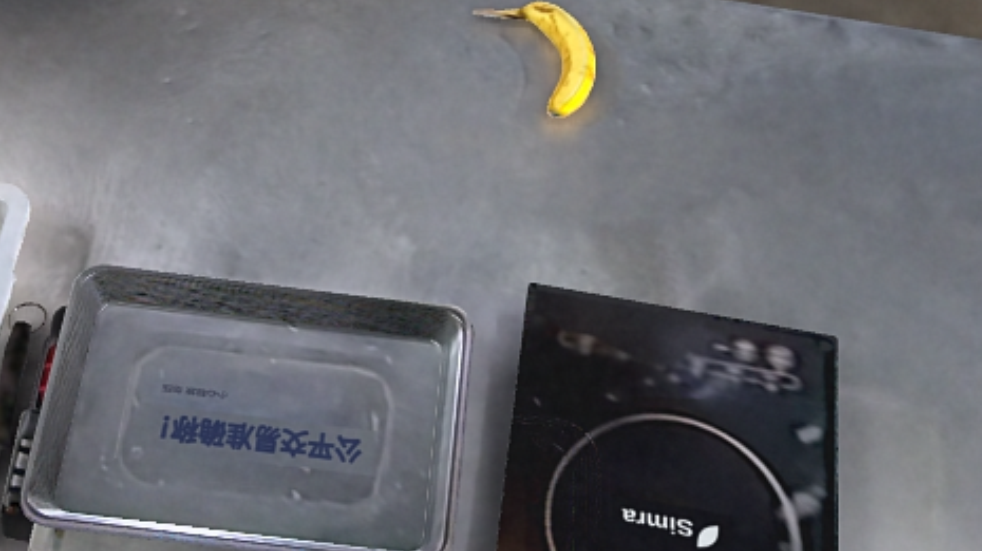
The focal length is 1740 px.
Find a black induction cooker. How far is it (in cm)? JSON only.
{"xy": [704, 524], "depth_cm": 146.9}
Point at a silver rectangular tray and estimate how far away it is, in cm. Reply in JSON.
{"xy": [131, 410], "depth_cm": 141.6}
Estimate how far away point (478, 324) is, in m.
1.637
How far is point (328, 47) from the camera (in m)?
1.811
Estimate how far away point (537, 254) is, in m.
1.687
